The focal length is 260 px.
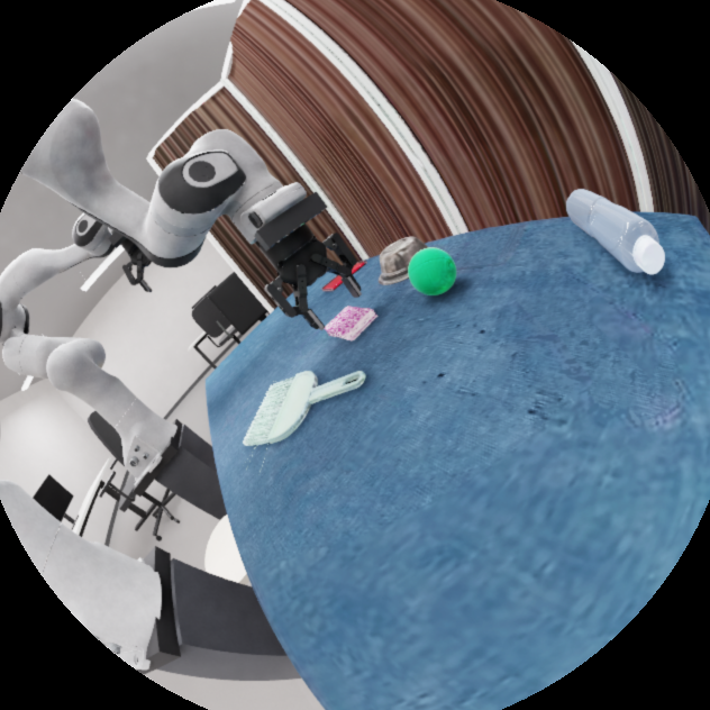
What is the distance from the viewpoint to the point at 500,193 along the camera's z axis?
1.595ft

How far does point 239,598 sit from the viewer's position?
24.9 centimetres

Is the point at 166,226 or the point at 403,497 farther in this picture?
the point at 166,226

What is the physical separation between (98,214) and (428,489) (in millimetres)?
485

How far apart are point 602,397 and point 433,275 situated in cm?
22.8

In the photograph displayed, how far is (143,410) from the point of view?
51.2 centimetres

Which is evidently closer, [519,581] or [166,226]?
[519,581]

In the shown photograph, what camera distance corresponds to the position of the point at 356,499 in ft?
0.591

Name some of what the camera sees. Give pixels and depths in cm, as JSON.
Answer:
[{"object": "clear plastic bottle", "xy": [582, 209], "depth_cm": 19.3}, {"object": "light green hand brush", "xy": [275, 420], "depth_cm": 32.2}, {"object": "green ball", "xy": [440, 275], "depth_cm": 29.5}]

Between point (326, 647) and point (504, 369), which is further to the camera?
point (504, 369)

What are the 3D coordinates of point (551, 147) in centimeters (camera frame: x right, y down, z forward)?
(42.7, -45.2, 33.1)

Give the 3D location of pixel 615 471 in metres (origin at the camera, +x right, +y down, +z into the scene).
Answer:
(0.142, 0.063, 0.083)

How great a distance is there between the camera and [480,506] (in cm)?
12.5

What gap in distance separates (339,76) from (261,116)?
481 mm

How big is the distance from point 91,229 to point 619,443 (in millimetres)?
881

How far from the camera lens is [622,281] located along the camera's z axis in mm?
151

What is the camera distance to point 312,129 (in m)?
0.619

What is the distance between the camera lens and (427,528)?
0.438 ft
